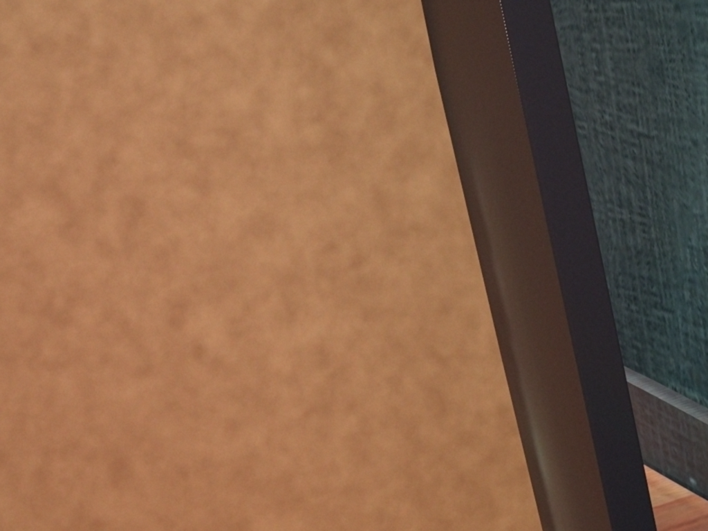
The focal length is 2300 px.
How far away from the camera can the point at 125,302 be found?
1.566 feet

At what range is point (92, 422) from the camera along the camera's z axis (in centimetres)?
47.9

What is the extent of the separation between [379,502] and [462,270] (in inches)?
2.11

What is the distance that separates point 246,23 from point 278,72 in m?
0.012

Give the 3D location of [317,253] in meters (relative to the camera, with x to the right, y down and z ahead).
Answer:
(-0.008, -0.003, 0.488)

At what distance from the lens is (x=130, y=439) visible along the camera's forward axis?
1.582 feet

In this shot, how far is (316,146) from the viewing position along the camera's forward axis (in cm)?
48.4

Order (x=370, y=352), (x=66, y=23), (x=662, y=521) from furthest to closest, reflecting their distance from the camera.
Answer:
1. (x=662, y=521)
2. (x=370, y=352)
3. (x=66, y=23)

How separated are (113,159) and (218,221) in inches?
1.03

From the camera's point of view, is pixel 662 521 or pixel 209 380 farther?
pixel 662 521

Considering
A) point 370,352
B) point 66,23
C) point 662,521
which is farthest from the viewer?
point 662,521

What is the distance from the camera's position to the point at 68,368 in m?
0.476

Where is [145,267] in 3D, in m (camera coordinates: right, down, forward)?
(-0.043, 0.001, 0.477)

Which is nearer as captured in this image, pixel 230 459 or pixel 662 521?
pixel 230 459

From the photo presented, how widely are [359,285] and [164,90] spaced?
0.060 metres

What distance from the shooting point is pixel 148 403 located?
18.98 inches

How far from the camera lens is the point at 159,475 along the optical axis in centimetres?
48.5

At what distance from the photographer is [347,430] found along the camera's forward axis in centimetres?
49.6

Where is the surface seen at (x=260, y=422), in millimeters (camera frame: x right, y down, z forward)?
(-20, 34, 490)

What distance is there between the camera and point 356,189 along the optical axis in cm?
48.8

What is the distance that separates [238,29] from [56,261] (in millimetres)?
61

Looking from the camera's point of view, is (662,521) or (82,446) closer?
(82,446)

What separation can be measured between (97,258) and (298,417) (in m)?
0.056
